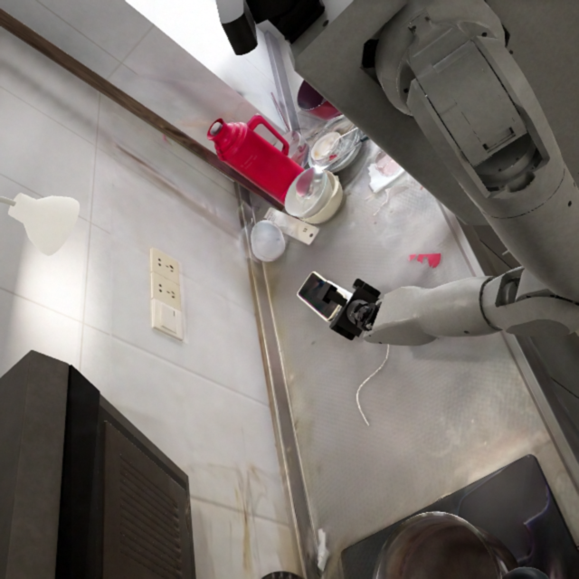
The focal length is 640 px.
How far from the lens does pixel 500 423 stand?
119.3 cm

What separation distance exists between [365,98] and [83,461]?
575mm

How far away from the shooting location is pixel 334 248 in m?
1.75

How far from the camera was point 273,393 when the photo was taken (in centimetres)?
159.4

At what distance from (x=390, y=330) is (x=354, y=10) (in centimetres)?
66.9

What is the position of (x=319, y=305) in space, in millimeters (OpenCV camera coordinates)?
(77, 40, 1617)

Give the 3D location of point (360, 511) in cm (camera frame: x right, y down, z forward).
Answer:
(14.9, 46.5, 133.0)

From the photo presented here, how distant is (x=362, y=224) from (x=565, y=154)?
30.75 inches

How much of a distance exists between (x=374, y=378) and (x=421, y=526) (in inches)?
17.31

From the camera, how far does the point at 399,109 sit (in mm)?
816

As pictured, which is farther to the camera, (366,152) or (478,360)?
(366,152)

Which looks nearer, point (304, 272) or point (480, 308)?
point (480, 308)

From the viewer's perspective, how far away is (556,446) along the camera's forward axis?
3.612 feet

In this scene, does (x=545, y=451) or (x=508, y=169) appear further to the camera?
(x=545, y=451)

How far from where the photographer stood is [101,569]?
2.386 feet

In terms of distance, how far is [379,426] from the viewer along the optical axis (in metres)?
1.39

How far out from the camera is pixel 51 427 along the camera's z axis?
0.74 m
